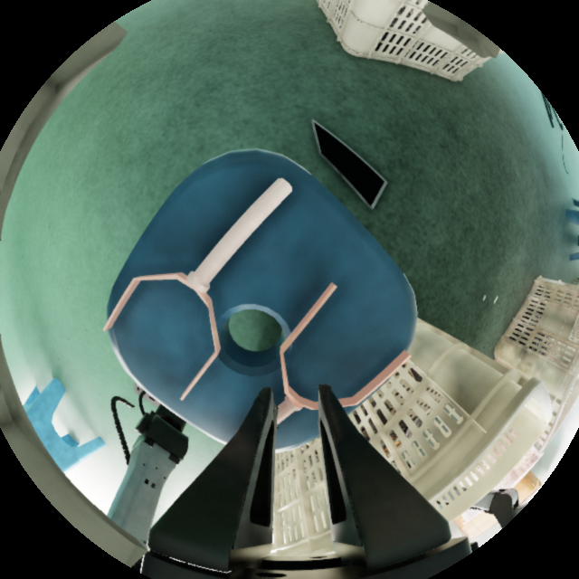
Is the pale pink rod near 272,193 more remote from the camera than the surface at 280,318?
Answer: no
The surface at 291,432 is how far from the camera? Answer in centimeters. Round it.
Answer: It's 13 centimeters away.
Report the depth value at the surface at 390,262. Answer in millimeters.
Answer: 109 millimeters.
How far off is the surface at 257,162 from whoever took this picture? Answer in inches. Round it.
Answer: The camera is 4 inches from the surface at 257,162.
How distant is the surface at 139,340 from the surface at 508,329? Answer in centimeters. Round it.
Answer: Looks like 77 centimeters.
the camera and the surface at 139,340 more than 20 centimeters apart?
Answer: no
